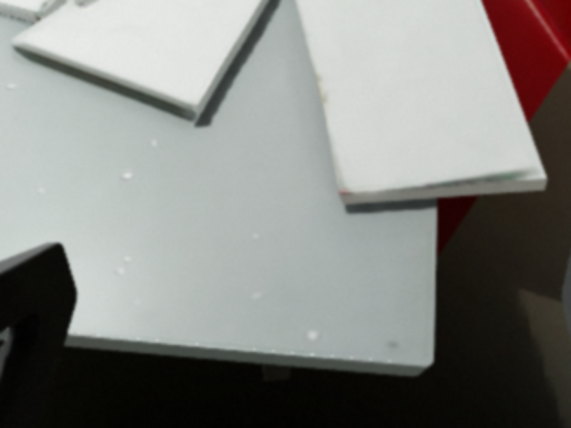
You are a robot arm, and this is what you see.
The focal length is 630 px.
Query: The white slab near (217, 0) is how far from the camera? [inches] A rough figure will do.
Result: Roughly 13 in.
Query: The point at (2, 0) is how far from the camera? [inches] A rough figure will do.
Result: Roughly 13 in.
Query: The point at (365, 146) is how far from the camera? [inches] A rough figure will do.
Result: Roughly 12 in.
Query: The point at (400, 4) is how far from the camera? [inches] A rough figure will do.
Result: Roughly 13 in.
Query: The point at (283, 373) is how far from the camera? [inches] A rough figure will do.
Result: Roughly 29 in.
